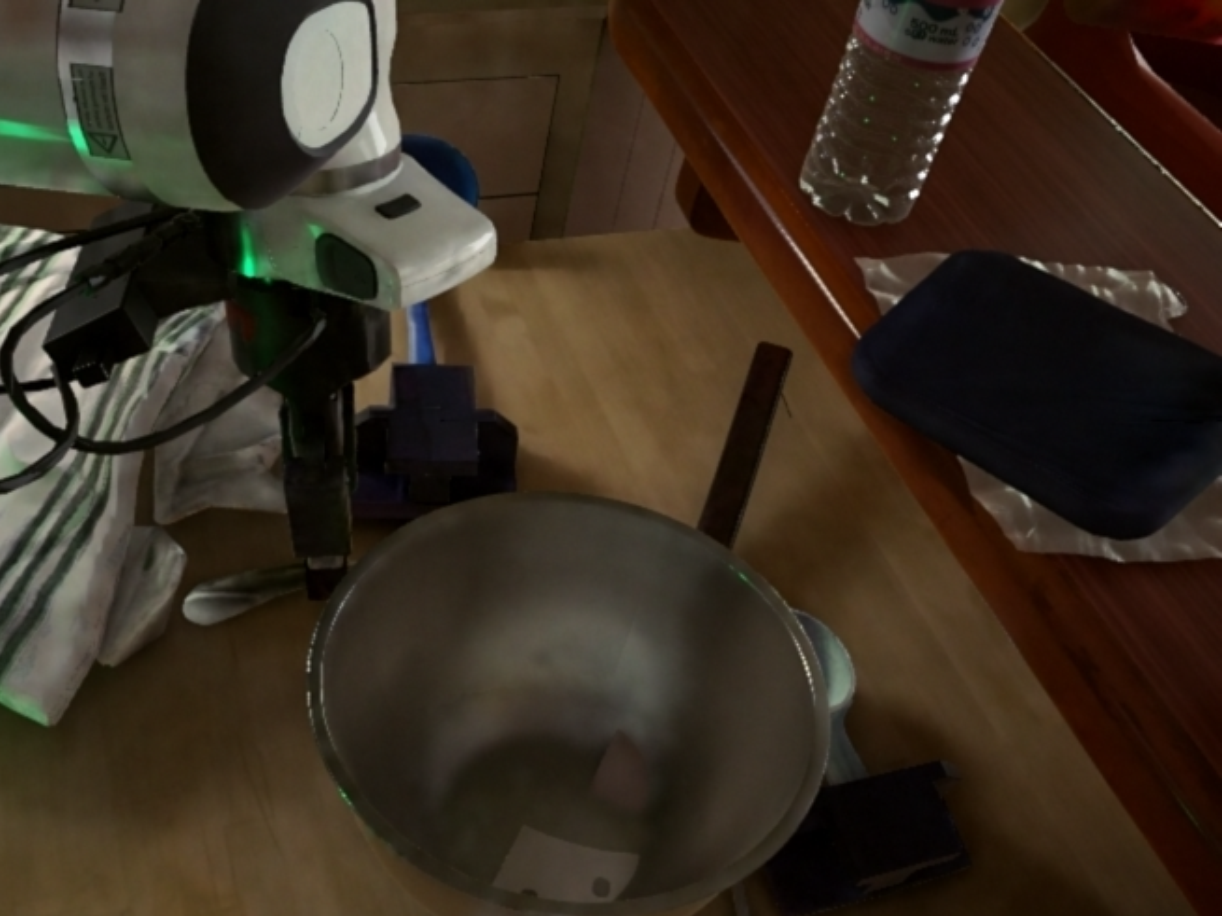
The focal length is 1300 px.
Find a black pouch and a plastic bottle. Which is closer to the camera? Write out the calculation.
Black pouch: pixel (1118, 461), depth ≈ 57.3 cm
Plastic bottle: pixel (881, 69), depth ≈ 63.8 cm
Depths: 57.3 < 63.8
Closer: black pouch
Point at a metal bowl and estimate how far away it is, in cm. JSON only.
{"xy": [500, 659], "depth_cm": 65.0}
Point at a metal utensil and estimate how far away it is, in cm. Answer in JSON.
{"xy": [247, 584], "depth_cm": 68.0}
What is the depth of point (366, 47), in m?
0.467
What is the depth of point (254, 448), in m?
0.708
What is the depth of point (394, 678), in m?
0.616
